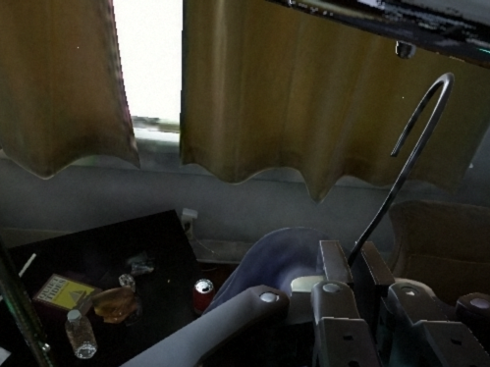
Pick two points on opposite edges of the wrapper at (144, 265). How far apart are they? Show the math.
Physical span ≈ 7.6 cm
Edge pixels: (131, 268), (154, 264)
Span in the image = sqrt((154 - 131)^2 + (268 - 264)^2) = 23 px
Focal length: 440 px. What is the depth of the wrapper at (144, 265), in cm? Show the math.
Distance from the camera = focal length * physical span / span in the image = 440 * 7.6 / 23 = 145.4 cm
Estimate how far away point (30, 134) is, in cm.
125.9
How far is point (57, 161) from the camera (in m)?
1.39
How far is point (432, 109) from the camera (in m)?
1.36
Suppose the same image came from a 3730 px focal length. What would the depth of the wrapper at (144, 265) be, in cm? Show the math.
Distance from the camera = focal length * physical span / span in the image = 3730 * 7.6 / 23 = 1232.5 cm
